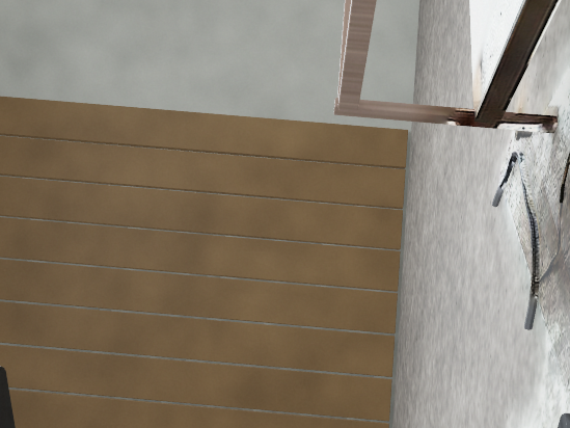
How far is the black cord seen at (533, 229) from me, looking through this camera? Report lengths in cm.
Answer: 162 centimeters
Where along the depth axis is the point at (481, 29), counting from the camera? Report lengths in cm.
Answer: 157 centimeters
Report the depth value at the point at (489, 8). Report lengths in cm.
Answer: 151 centimeters
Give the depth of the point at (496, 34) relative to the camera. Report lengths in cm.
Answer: 143 centimeters
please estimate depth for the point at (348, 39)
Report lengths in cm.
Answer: 138 centimeters
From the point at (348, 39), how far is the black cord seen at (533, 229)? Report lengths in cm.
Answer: 58 centimeters
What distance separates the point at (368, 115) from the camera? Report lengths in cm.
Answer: 157 centimeters
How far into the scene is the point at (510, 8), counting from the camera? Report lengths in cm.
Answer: 135 centimeters
